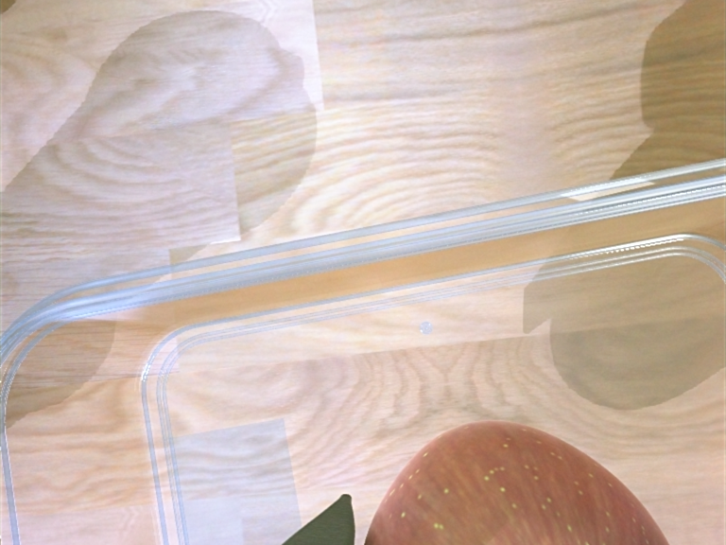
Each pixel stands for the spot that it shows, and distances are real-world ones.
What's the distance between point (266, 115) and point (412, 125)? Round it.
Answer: 6 cm.
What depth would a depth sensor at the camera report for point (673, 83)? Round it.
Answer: 22 cm.
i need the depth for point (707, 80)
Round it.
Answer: 21 cm.
